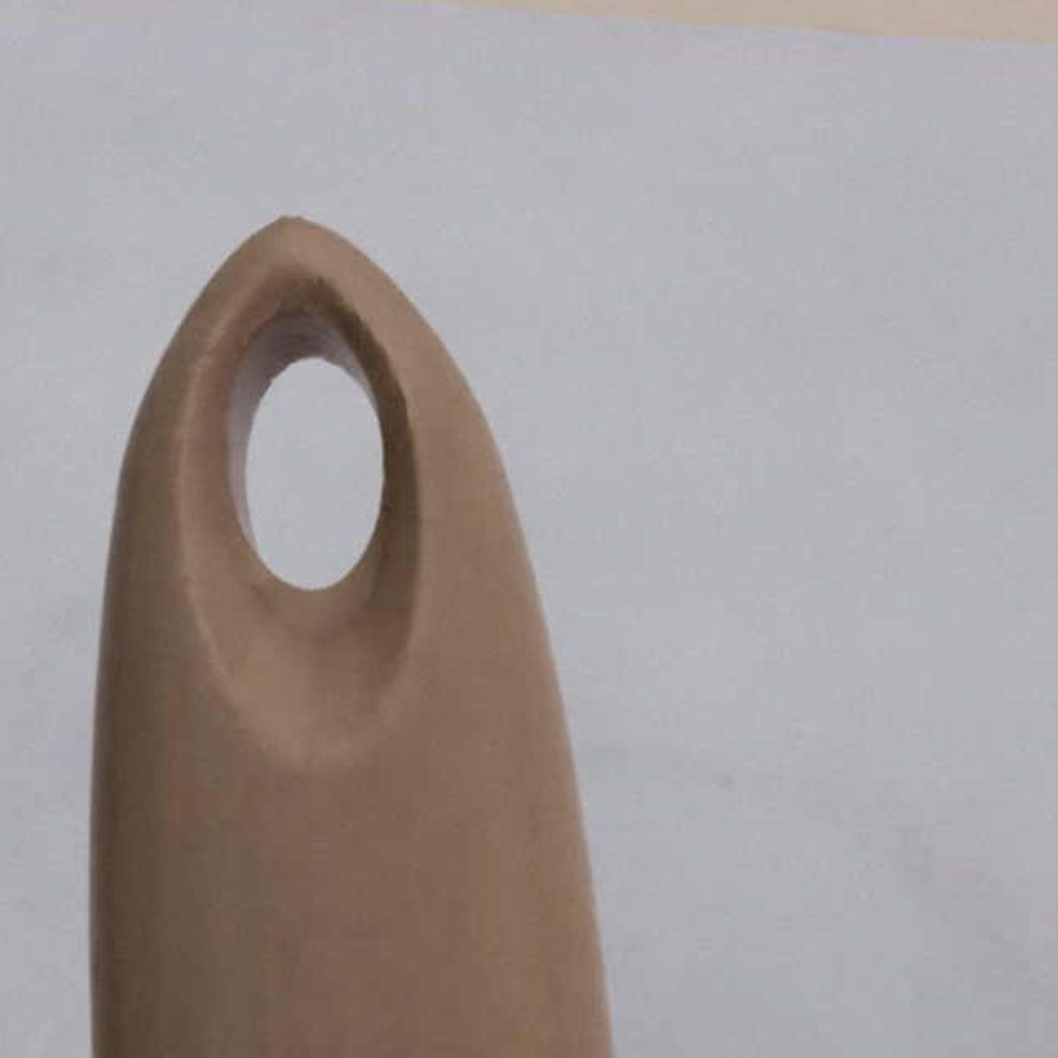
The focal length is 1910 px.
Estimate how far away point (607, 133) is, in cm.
31.8
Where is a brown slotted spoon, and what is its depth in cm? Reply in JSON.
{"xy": [339, 740], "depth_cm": 8.5}
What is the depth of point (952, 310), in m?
0.291
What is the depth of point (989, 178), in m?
0.302
